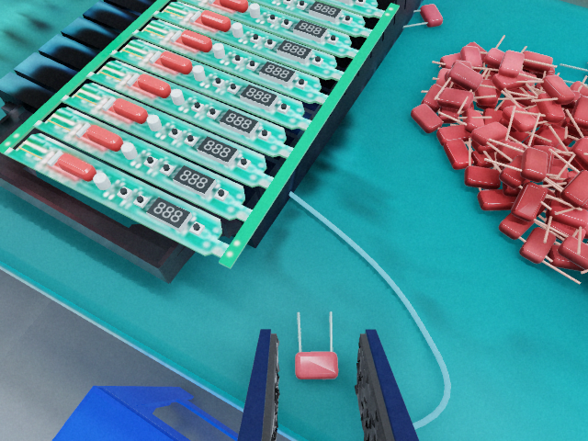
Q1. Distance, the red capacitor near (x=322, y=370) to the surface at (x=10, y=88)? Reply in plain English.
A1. Going straight from the red capacitor near (x=322, y=370) to the surface at (x=10, y=88) covers 189 millimetres.

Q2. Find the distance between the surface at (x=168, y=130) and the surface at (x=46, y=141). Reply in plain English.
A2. The straight-line distance between the surface at (x=168, y=130) and the surface at (x=46, y=141) is 51 millimetres.

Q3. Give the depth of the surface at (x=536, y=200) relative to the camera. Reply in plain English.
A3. From the viewpoint of this photo, the surface at (x=536, y=200) is 189 millimetres away.

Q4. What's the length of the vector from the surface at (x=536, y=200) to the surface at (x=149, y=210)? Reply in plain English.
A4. Measured point to point, the surface at (x=536, y=200) and the surface at (x=149, y=210) are 161 millimetres apart.

